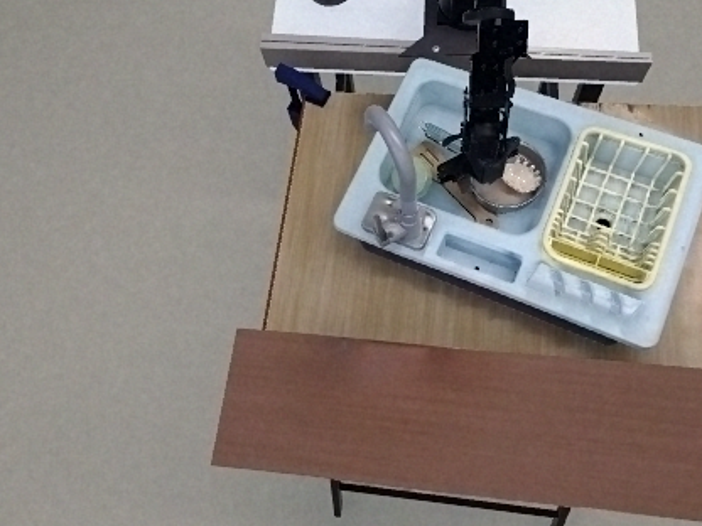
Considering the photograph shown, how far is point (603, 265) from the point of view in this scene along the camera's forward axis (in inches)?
31.15

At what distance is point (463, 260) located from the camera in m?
0.820

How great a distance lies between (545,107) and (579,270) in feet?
0.724

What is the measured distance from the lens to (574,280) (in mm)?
738

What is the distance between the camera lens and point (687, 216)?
0.770m

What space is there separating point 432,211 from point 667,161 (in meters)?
0.288

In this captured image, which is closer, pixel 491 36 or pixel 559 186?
pixel 491 36

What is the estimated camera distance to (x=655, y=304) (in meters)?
0.738

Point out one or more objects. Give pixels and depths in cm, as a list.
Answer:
- blue toy sink [373, 201]: 80.9 cm
- yellow basket [606, 262]: 77.1 cm

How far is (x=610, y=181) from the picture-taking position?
853 millimetres

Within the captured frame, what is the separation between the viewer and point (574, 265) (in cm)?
75.7

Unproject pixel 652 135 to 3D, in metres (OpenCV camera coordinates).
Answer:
(0.367, -0.155, 0.810)

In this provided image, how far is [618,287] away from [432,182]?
269mm

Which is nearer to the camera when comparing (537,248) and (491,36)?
(491,36)

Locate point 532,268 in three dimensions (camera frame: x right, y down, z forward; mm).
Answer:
(209, 7, 767)

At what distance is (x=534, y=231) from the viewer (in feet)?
2.568

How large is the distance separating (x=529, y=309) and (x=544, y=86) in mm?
978

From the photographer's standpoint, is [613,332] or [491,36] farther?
[613,332]
